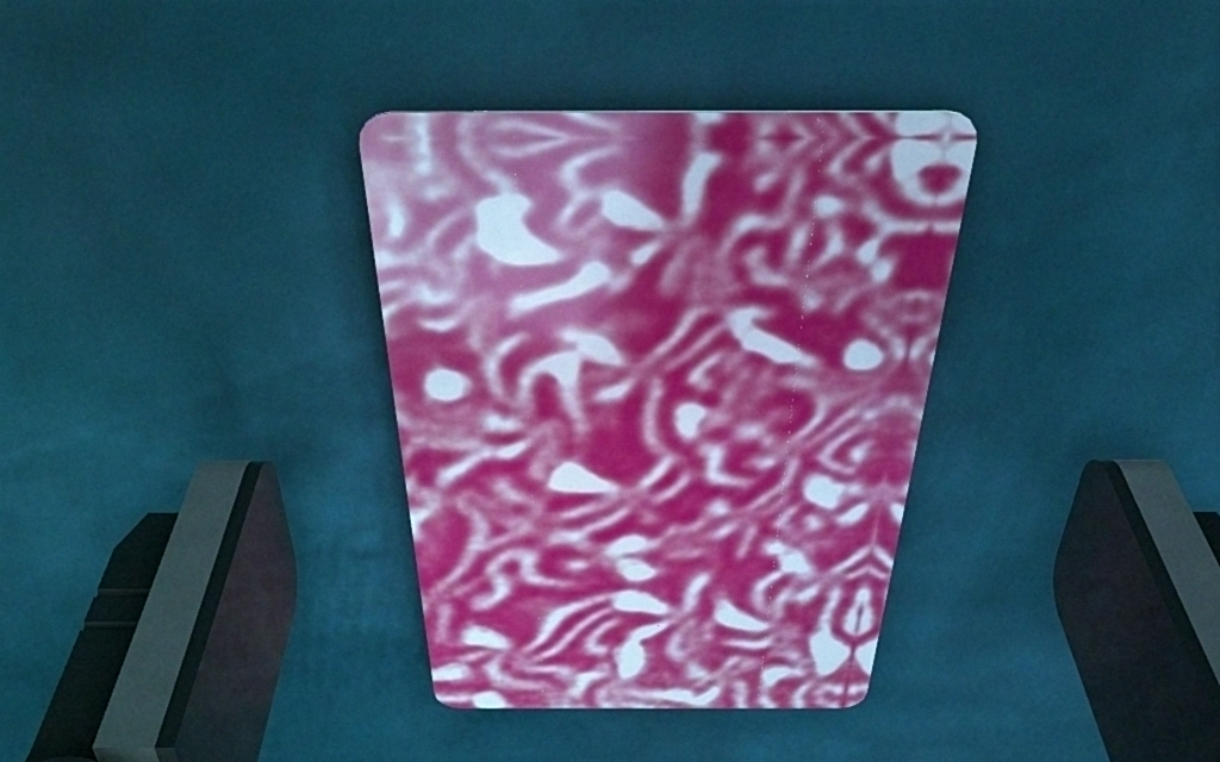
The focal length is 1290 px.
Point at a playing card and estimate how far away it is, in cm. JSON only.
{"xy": [673, 519], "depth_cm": 14.9}
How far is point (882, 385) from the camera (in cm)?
13.7
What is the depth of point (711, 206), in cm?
12.3
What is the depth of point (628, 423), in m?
0.140
